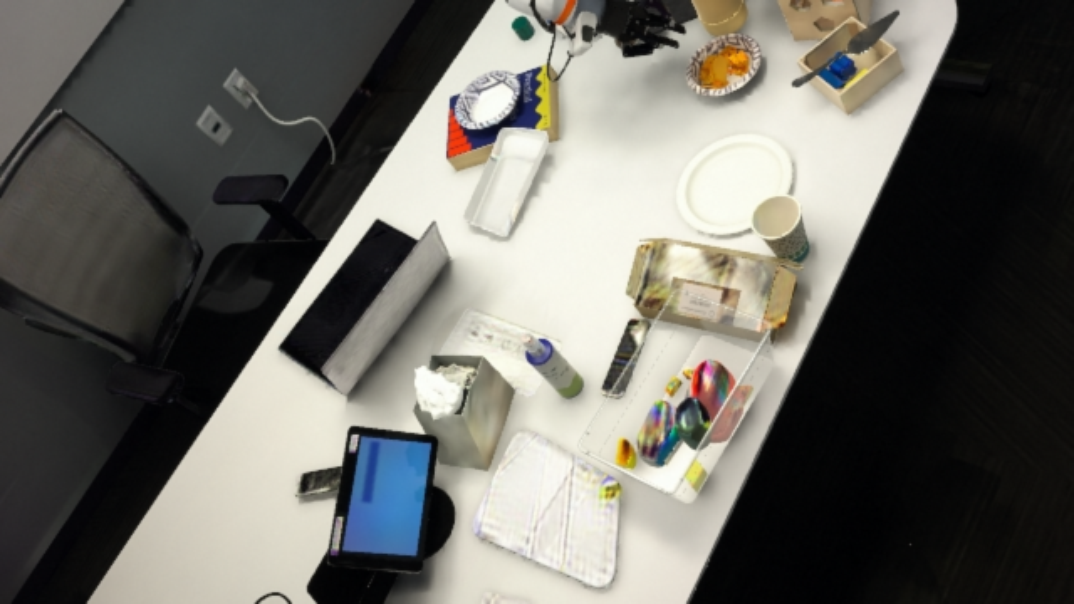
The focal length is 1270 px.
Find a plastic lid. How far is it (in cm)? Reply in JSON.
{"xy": [536, 505], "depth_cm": 217.5}
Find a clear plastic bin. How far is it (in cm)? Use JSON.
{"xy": [687, 338], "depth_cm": 218.8}
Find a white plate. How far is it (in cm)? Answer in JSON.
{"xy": [707, 183], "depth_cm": 237.6}
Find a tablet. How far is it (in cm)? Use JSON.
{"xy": [385, 468], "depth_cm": 219.6}
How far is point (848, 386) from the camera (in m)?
2.865
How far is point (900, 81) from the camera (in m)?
2.299
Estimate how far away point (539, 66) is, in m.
2.748
